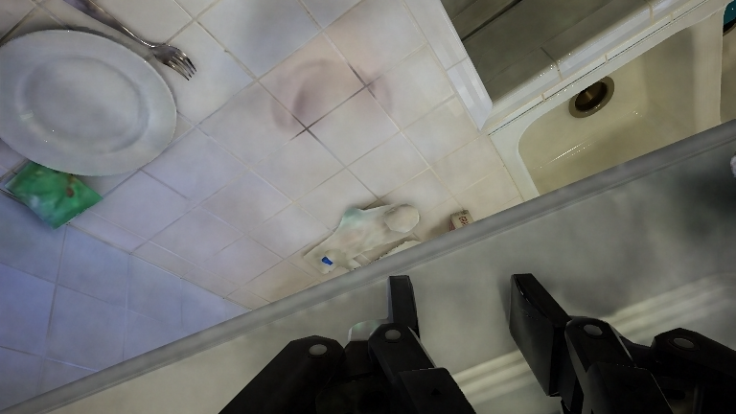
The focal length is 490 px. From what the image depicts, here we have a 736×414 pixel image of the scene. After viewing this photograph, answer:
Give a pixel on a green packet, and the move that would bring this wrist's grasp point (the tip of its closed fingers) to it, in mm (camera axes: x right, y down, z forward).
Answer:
(34, 182), offset (-485, -65, 502)

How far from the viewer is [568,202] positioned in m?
0.196

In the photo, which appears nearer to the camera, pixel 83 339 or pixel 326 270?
pixel 83 339

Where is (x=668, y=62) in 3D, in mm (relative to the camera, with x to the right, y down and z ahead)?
(613, -294, 1006)

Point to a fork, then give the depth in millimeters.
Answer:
(165, 50), 597 millimeters

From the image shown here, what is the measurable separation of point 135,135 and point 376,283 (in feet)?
1.897

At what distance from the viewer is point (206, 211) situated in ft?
2.672

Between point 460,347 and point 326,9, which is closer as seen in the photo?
point 460,347

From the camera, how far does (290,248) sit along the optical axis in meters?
0.943

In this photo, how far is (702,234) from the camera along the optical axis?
0.172m

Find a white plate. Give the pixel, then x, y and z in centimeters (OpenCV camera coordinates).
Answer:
(91, 99), at (-34.7, -13.5, 61.8)

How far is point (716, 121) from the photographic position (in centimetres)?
105.8

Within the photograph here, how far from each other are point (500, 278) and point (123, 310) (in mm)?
723

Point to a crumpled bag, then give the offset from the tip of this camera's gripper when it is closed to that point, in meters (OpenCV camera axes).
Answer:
[326,258], offset (-0.114, 0.070, 0.812)

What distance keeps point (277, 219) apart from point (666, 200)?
74.4 cm

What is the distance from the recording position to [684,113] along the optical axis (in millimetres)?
1076

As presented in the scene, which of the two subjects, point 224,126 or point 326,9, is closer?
point 326,9

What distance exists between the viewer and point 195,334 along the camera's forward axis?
20.9 centimetres

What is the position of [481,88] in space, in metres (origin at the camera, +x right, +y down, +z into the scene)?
(0.180, -0.188, 0.781)

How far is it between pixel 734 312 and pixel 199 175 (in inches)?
28.01

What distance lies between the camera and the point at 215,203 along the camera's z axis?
31.77 inches
